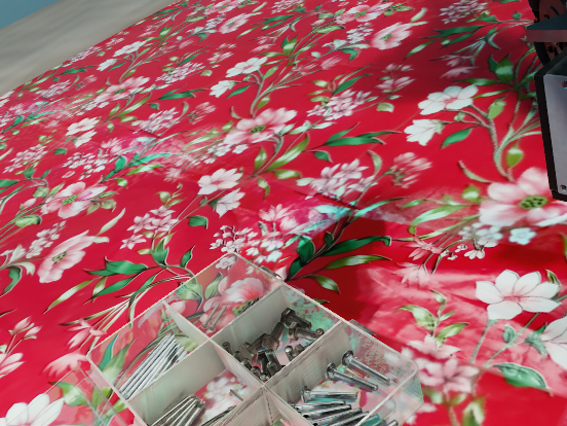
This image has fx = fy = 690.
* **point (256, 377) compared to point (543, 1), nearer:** point (256, 377)
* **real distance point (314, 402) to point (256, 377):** 4.3cm
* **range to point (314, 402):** 46.4cm
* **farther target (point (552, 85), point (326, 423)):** point (326, 423)
